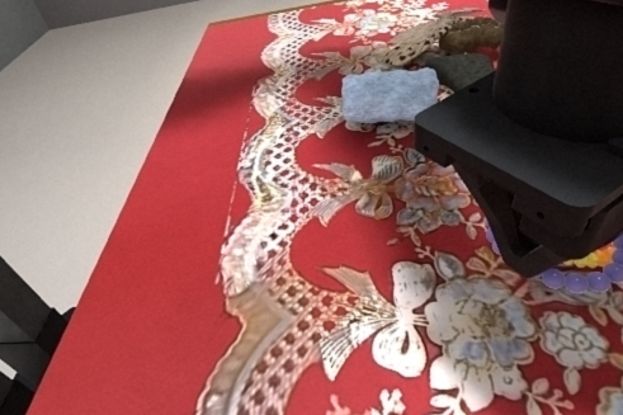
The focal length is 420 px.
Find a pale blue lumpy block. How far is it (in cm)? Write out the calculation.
Location: (400, 88)
Endpoints: (342, 100), (437, 92)
Span in the image = √((437 - 342)² + (100 - 92)²) = 95 px
Real span ≈ 7.7 cm
Depth = focal length × real span / span in the image = 420 × 7.7 / 95 = 34.0 cm
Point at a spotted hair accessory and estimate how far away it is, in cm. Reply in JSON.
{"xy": [471, 34], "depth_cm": 41.5}
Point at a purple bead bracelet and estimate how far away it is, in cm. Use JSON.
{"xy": [621, 274], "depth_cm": 19.5}
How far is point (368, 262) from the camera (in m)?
0.267
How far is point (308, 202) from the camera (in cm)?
31.9
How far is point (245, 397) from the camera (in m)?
0.219
